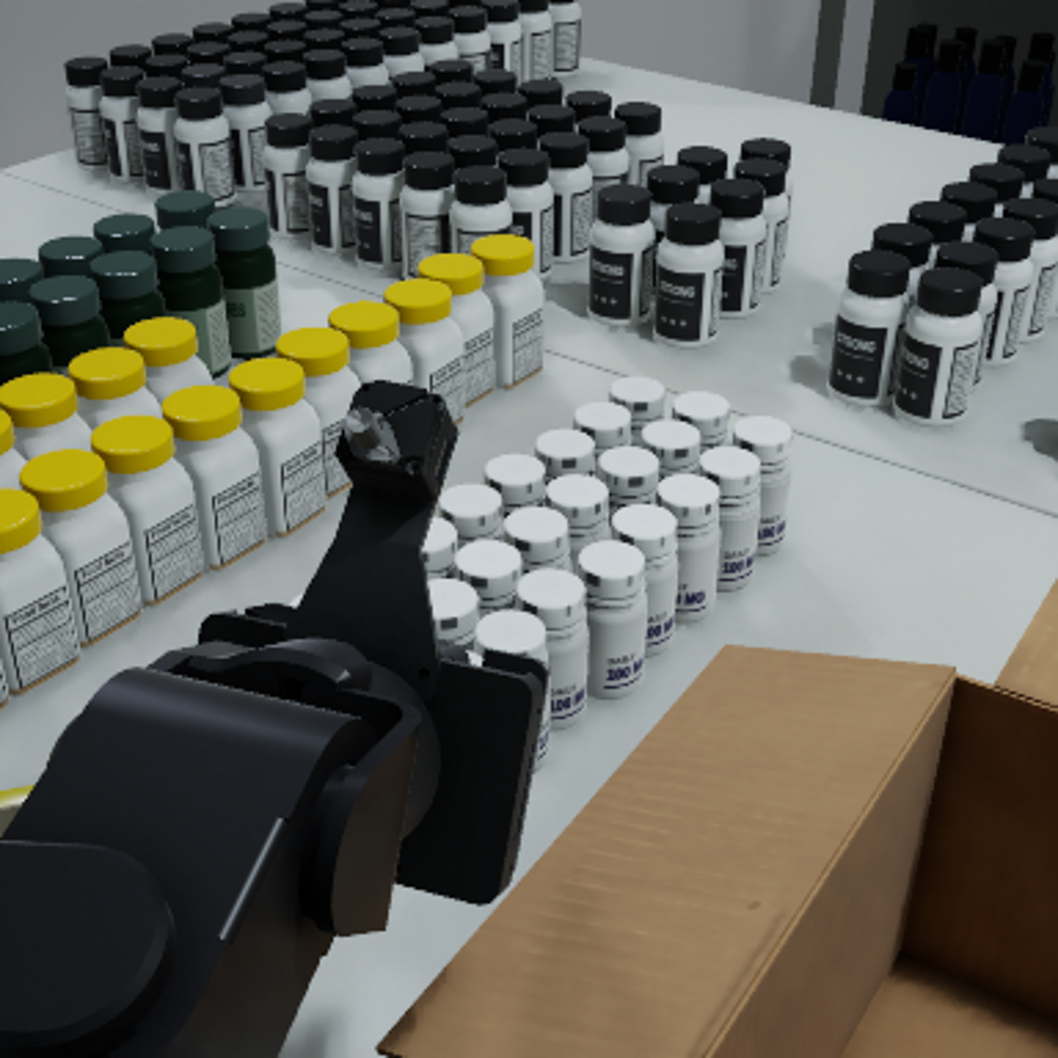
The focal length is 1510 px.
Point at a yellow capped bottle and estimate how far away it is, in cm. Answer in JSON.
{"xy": [296, 500], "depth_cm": 91.6}
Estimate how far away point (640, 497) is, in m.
0.84
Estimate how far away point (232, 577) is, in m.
0.89
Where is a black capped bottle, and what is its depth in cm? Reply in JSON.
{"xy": [624, 285], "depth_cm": 115.0}
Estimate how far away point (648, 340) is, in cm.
115.3
